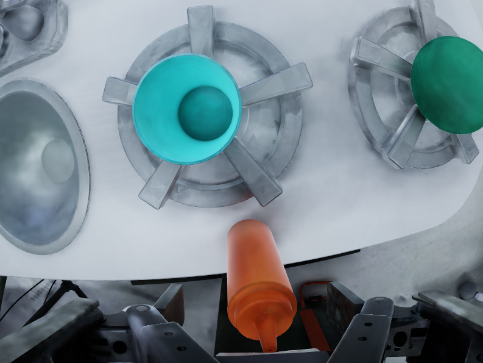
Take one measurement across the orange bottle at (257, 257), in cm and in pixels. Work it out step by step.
True span ≈ 3.3 cm
Edge pixels: (226, 263), (279, 254)
Apparent span = √((279 − 226)² + (263 − 254)²) = 54 px
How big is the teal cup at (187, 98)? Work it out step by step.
True span ≈ 4.9 cm
Edge pixels: (187, 53), (187, 164)
Apparent span = 164 − 53 = 111 px
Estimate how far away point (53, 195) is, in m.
0.266
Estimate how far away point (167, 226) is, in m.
0.209
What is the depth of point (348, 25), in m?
0.186
